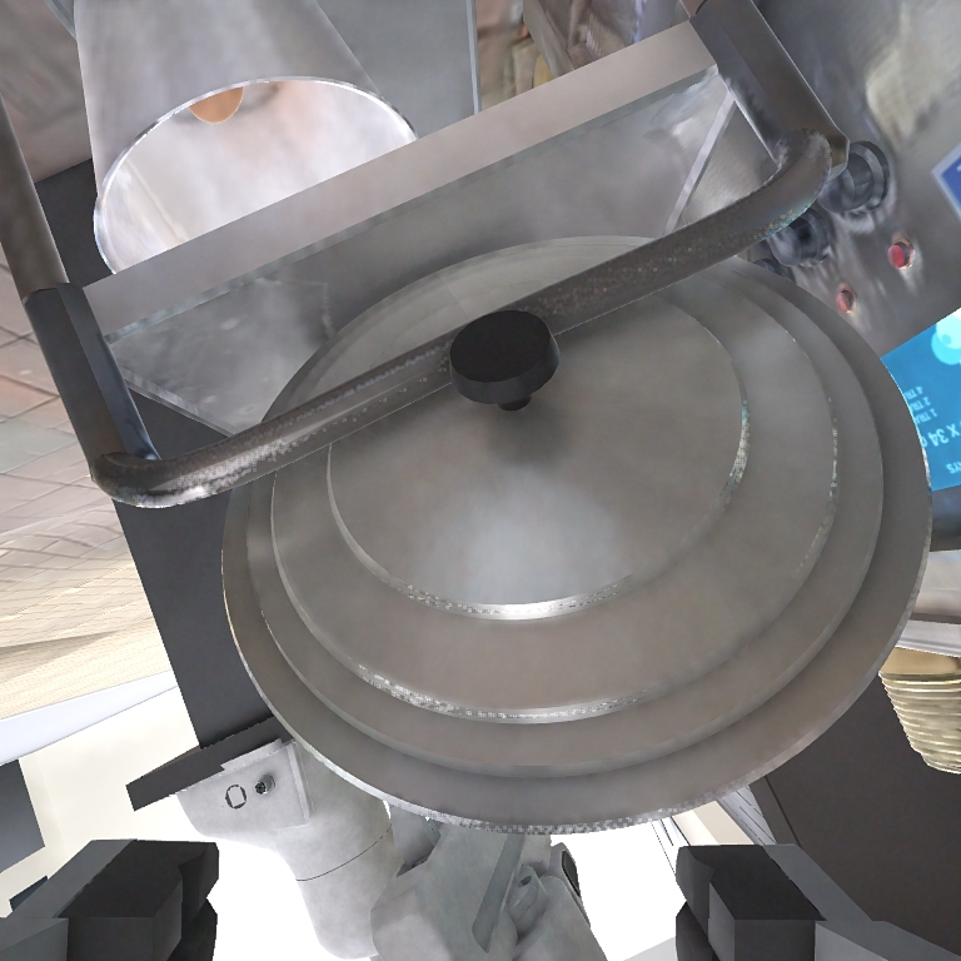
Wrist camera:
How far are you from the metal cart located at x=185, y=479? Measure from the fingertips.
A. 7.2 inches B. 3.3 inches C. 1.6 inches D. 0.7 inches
A.
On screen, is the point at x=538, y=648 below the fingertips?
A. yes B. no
B.
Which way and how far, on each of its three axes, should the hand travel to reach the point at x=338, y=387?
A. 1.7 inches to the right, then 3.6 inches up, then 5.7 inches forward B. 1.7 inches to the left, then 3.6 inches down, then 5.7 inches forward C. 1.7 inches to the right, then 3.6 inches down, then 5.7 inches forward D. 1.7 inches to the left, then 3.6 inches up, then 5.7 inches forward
D.
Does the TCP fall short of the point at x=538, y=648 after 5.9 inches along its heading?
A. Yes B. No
B.
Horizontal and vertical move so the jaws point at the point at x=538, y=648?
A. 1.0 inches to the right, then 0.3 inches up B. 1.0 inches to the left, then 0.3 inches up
A.
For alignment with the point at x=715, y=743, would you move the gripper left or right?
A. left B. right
B.
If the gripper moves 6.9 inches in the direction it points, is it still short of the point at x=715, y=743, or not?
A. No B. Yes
A.
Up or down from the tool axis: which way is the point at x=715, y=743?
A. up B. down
B.
